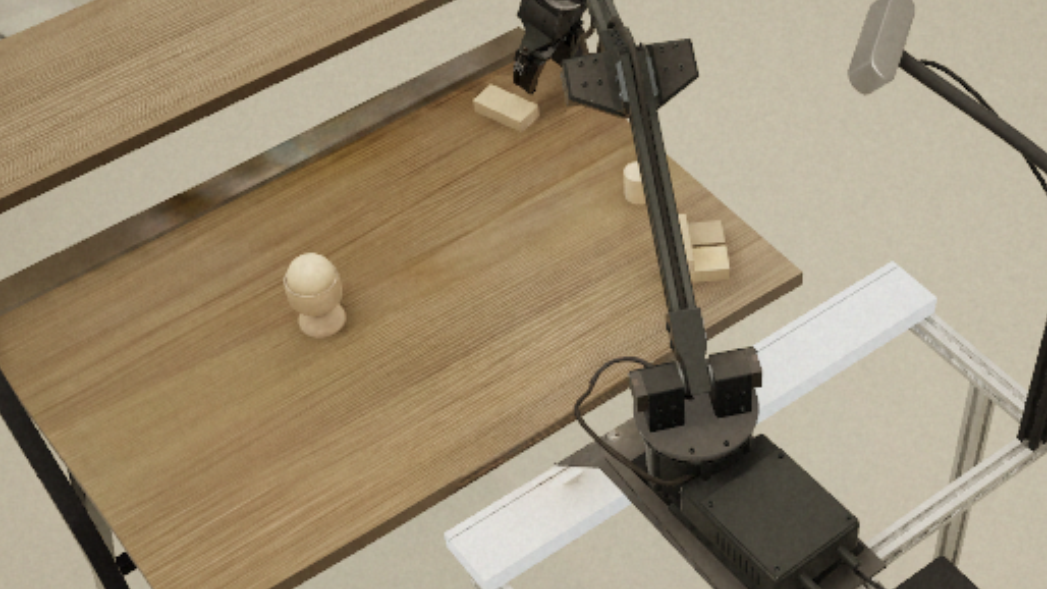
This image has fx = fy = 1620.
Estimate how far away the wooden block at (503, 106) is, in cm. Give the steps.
Actual span ≈ 6.3 cm
Endpoints: (478, 95), (533, 120)
Apparent span = √((533 − 478)² + (120 − 95)²) = 60 px
Depth = focal length × actual span ÷ apparent span = 1620 × 6.3 ÷ 60 = 170.1 cm
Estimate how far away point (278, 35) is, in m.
1.508
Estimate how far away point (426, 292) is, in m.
1.486
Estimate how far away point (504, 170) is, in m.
1.585
